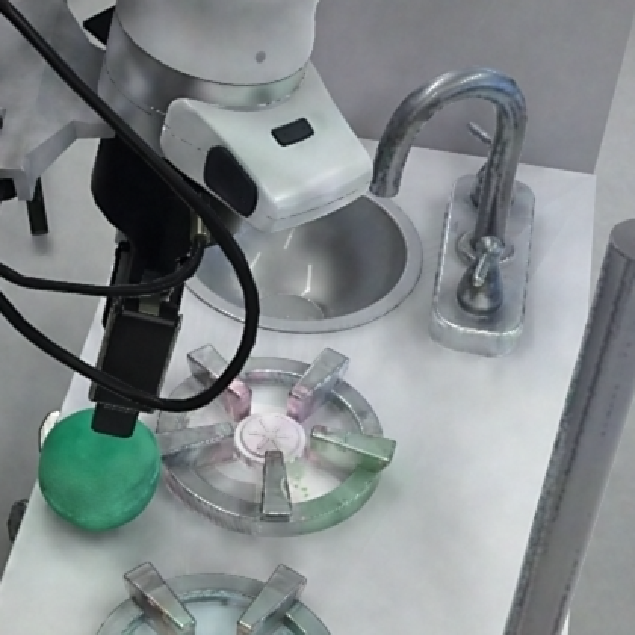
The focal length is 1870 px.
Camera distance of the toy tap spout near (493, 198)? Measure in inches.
45.3 in

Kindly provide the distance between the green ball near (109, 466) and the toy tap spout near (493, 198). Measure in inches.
12.4 in

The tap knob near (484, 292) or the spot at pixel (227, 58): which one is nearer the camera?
the spot at pixel (227, 58)

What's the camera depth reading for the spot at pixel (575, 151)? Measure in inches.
50.4 in

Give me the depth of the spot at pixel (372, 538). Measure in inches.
40.4 in

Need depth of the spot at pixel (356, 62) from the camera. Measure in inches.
49.5 in

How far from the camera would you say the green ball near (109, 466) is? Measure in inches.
38.5 in

